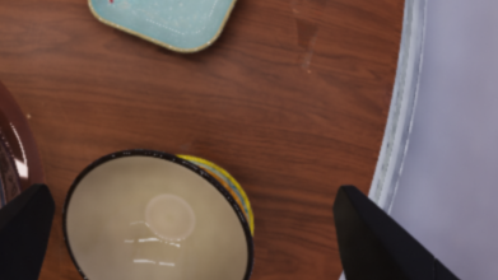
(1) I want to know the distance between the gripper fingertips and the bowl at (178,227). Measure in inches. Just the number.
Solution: 6.1
